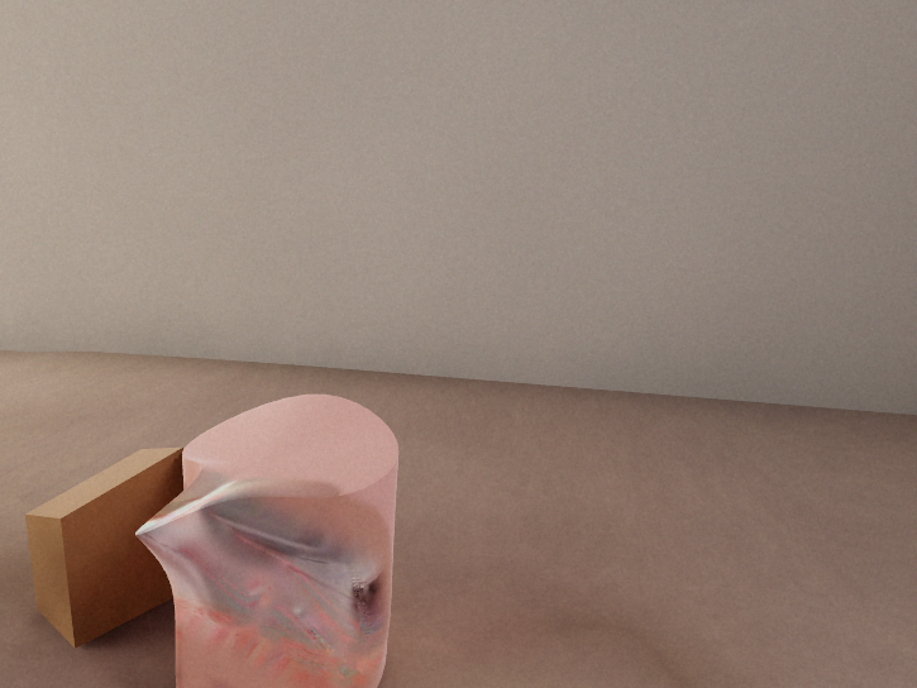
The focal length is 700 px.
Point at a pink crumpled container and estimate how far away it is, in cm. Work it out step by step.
Location: (233, 558)
Edges: (163, 567), (393, 556)
Size in pixels = √((393 - 163)² + (567 - 556)²) = 230 px
True size ≈ 29.2 cm
Depth = focal length × true size / size in pixels = 700 × 29.2 / 230 = 88.9 cm
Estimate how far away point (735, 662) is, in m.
1.095
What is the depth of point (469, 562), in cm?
134.5
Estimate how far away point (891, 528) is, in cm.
154.0
